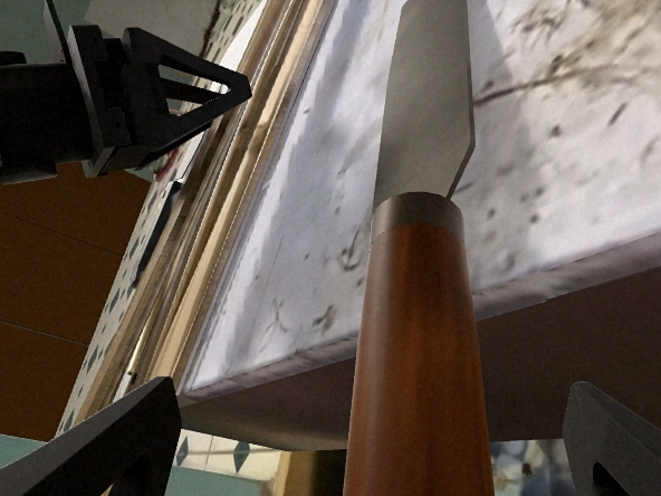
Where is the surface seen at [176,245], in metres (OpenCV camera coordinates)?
(-0.093, -0.002, 0.329)

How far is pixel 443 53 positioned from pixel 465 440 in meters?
0.17

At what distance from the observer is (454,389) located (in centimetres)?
12.4

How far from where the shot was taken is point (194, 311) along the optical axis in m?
0.39

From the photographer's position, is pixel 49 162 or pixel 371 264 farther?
pixel 49 162

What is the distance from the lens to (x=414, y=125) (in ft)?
0.70

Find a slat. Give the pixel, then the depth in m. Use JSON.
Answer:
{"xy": [232, 200], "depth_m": 0.405}

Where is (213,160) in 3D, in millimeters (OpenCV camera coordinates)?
(-74, -56, 340)

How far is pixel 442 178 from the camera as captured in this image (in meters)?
0.18

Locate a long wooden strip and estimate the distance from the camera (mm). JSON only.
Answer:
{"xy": [171, 234], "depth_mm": 327}

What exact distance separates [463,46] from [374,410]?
6.06 inches

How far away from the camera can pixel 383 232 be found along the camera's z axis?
16.2 cm

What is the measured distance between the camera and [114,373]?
0.30 meters

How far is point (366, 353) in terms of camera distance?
137 millimetres

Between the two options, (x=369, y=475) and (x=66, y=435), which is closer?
(x=66, y=435)

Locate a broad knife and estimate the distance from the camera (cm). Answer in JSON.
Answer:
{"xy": [427, 465], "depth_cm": 11.1}

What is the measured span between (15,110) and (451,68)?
223mm

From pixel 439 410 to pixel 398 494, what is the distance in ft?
0.07

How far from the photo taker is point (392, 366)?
5.05 inches

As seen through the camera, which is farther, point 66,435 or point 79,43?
point 79,43
